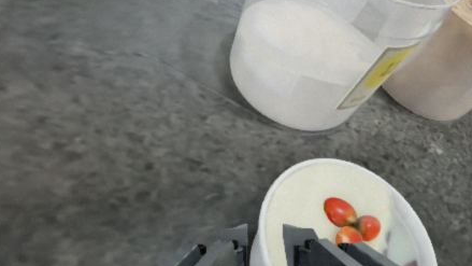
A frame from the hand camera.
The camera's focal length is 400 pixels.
fingertip line-up move for the spot at column 225, row 42: Left: 0.04 m and up: 0.14 m
sideways and up-down gripper shift to the spot at column 186, row 56: Left: 0.07 m and up: 0.12 m
the red oval fruit located at column 332, row 209 approach depth from the fingertips: 0.05 m
Up or down in image to aim the fingers at the spot at column 337, row 131: Up
L/R offset from the fingertips to the spot at column 337, row 131: Right: 0.09 m
